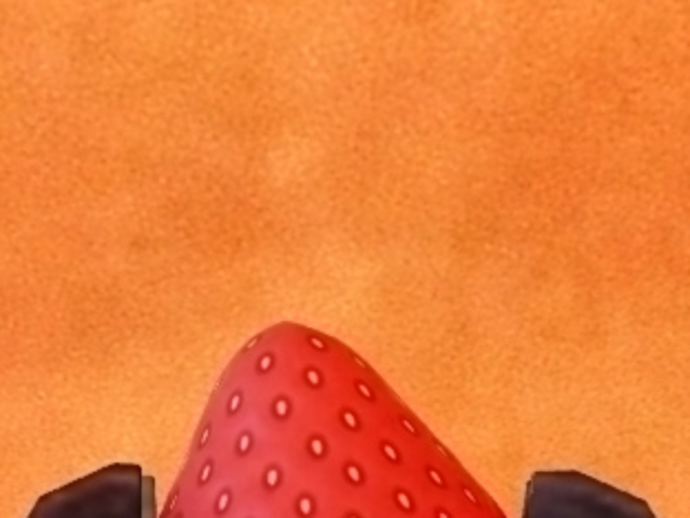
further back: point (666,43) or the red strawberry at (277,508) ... point (666,43)
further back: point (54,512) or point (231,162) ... point (231,162)
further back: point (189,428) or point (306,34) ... point (189,428)
